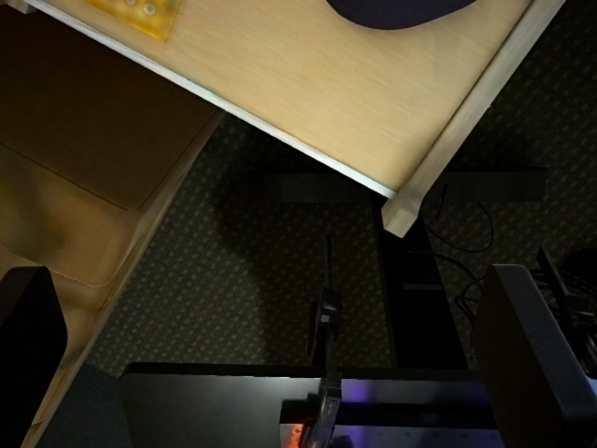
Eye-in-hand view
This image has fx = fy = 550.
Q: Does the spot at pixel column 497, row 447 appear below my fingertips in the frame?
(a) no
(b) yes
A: b
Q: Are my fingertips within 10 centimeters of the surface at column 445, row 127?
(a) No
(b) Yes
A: a
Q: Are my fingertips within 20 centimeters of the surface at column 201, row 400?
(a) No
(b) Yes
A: a
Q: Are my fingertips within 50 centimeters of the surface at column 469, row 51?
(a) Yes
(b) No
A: a
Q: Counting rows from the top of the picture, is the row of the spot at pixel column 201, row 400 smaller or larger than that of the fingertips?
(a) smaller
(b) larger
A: b
